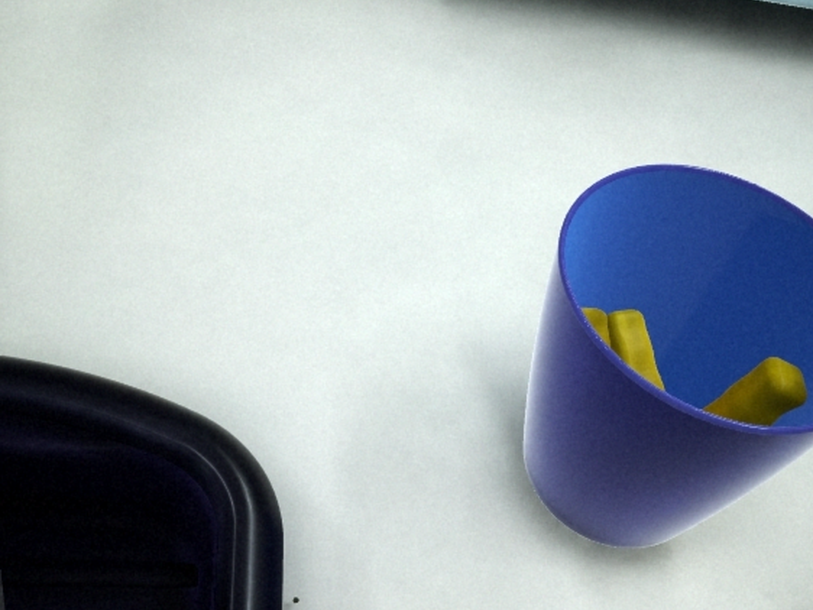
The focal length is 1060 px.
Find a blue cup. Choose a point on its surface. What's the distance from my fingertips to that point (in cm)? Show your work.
Where the fingertips would meet: pixel (502, 443), depth ≈ 10.0 cm
Blue cup: pixel (603, 469), depth ≈ 24.1 cm
Ahead = object depth - fingertip depth = 24.1 - 10.0 = 14.1 cm
Right of the fingertips ≈ 2.8 cm
Down from the fingertips ≈ 2.9 cm
Distance = √(ahead² + right² + down²) = √(14.1² + 2.8² + 2.9²) = 14.7 cm
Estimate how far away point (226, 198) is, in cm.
32.9
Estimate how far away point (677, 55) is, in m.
0.443
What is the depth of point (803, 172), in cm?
40.9
